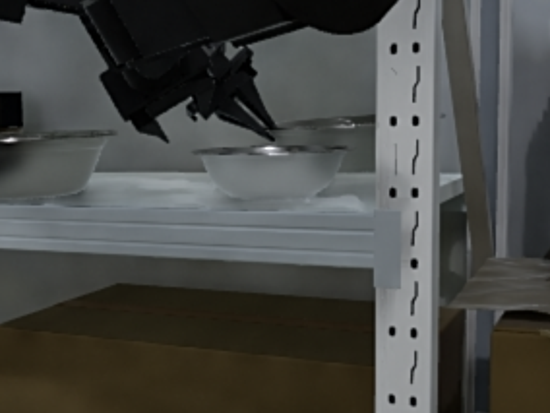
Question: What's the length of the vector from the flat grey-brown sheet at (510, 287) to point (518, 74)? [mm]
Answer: 422

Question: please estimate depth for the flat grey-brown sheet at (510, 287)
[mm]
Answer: 972

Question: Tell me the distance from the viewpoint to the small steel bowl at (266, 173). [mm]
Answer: 964

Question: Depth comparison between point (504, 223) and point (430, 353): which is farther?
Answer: point (504, 223)

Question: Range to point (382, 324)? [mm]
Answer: 861

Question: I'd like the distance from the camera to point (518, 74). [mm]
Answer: 1306

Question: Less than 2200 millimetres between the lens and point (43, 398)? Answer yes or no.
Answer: yes

